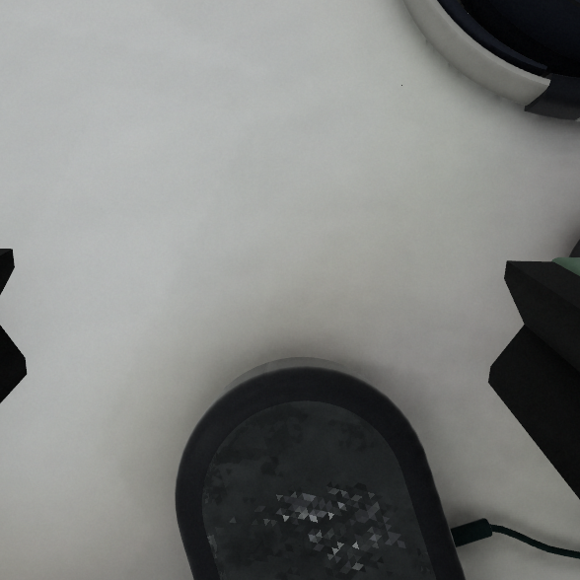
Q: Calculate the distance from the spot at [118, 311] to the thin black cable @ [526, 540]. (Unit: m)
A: 0.183
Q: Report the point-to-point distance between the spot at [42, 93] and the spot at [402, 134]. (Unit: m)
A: 0.150
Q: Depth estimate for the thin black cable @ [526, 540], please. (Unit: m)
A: 0.219
